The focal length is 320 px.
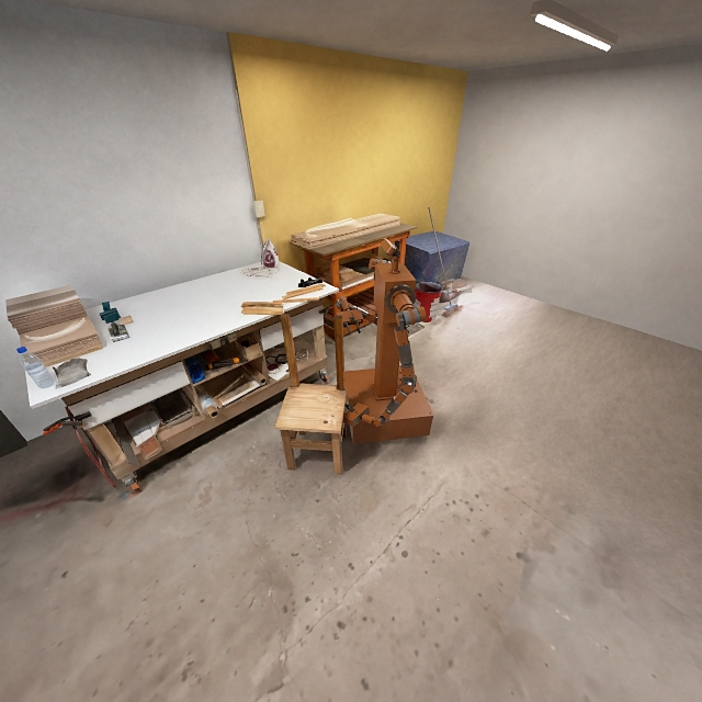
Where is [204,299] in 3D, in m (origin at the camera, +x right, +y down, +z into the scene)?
(-1.028, -0.358, 2.238)

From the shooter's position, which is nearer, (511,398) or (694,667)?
(694,667)

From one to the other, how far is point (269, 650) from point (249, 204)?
2.90 metres

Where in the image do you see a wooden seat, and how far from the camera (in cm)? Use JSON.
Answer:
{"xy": [301, 408], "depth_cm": 192.3}

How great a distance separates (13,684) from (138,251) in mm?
2312

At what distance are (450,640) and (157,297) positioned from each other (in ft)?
8.54

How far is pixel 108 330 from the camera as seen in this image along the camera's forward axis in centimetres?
190.8

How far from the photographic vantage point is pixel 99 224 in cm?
208.6

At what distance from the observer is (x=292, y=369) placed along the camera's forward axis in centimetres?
199.7

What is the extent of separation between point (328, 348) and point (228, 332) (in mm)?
1460

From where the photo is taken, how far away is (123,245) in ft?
7.28

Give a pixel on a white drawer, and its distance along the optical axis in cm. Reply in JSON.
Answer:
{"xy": [94, 414], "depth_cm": 166.3}

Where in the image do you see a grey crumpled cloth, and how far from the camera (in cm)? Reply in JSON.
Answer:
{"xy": [70, 371], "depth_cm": 156.5}

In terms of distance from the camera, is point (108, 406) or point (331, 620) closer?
point (331, 620)

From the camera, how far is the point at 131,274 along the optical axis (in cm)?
232.5

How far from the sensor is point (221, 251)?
2.69 meters

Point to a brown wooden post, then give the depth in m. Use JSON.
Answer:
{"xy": [341, 376], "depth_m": 1.996}

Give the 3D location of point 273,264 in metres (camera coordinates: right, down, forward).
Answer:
(-0.656, -0.730, 2.704)

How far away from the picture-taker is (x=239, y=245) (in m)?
2.78

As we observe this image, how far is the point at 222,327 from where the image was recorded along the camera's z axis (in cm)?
193.2

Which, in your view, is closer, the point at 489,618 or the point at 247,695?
the point at 247,695
